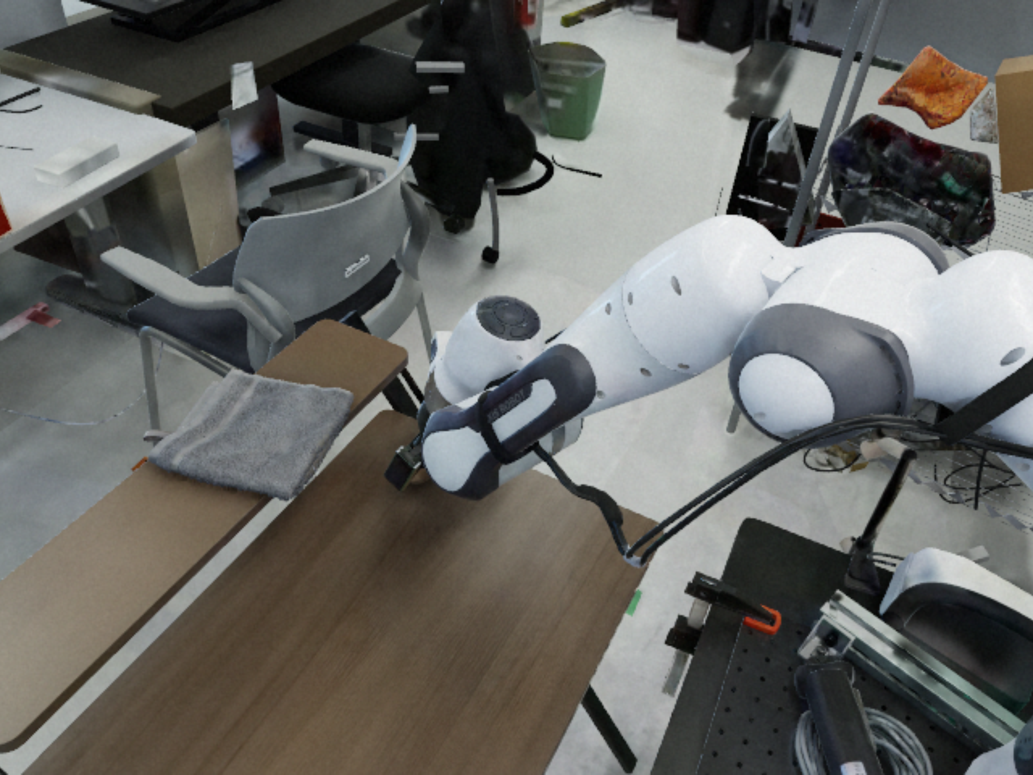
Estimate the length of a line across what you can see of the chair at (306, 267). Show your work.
Physical size: about 63.0 cm
Edge pixels: (127, 311), (429, 238)
Apparent size = sqrt((429 - 127)^2 + (311 - 238)^2) = 311 px
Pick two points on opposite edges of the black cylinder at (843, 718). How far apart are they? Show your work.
Physical size: about 5.0 cm
Edge pixels: (815, 727), (864, 713)
Apparent size = sqrt((864 - 815)^2 + (727 - 713)^2) = 51 px
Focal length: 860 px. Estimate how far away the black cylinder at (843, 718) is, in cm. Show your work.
Depth = focal length * physical size / apparent size = 860 * 5.0 / 51 = 84.3 cm
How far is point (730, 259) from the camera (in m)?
0.63
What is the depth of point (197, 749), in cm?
86.9
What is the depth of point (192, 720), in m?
0.89
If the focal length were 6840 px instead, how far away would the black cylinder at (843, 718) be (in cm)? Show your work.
Depth = focal length * physical size / apparent size = 6840 * 5.0 / 51 = 670.6 cm
